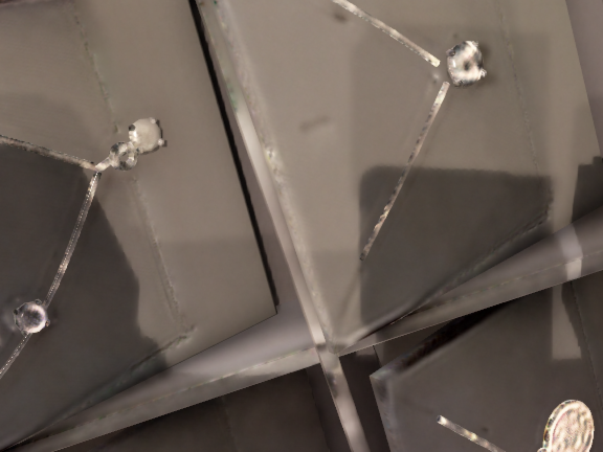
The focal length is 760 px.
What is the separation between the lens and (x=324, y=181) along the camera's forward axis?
109 mm

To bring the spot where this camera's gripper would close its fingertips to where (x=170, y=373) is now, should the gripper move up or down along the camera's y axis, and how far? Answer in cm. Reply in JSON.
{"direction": "down", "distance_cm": 2.6}

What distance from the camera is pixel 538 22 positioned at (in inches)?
4.96

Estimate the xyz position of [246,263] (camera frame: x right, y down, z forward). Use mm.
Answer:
(-10, 6, 131)

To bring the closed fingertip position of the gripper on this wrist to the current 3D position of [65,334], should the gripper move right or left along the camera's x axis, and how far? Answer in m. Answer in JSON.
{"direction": "left", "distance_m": 0.034}

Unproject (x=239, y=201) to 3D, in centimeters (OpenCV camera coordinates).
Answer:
(-1.1, -0.4, 12.8)

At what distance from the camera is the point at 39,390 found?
4.63 inches

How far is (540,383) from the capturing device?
13.2cm

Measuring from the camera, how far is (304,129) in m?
0.107

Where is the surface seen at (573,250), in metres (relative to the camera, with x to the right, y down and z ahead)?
(0.043, 0.004, 0.122)

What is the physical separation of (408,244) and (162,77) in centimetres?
4.7

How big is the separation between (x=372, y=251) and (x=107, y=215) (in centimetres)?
4.2

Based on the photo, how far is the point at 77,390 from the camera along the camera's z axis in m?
0.120

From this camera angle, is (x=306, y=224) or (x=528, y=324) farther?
(x=528, y=324)

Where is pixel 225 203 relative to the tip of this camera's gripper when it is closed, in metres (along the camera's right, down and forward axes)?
(-0.009, -0.002, 0.058)

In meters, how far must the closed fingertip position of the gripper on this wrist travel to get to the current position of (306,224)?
0.039

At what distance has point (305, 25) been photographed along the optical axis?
105 mm

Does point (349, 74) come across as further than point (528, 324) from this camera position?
No

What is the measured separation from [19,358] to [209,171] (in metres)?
0.042

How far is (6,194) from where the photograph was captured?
0.365 ft

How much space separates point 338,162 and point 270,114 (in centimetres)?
1.3

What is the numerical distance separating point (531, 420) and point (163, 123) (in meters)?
0.080

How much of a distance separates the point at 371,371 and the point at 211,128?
0.056m

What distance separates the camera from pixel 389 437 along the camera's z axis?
0.380 feet
